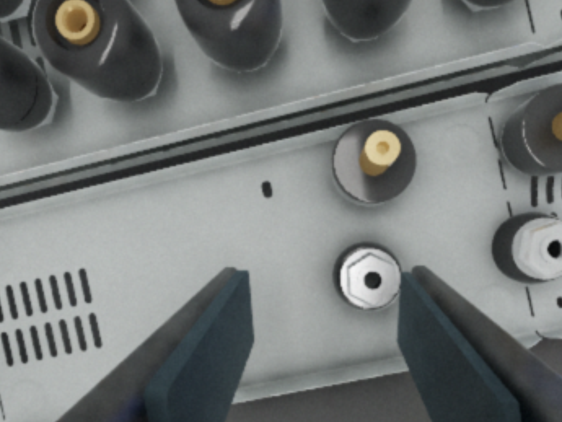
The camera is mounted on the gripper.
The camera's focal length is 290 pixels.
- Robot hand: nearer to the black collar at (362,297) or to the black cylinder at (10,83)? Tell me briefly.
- Pretty sure it's the black collar.
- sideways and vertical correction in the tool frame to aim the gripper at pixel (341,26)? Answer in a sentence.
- It's 0.2 inches right and 3.2 inches up in the gripper's frame.
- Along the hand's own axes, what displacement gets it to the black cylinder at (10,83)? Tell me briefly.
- You'd move 4.0 inches left, 2.4 inches up and 1.2 inches forward.
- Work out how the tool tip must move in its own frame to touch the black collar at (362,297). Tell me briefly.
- It's 0.6 inches right, 0.5 inches down and 1.3 inches forward.
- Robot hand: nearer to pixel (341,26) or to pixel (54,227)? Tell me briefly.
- Pretty sure it's pixel (341,26).
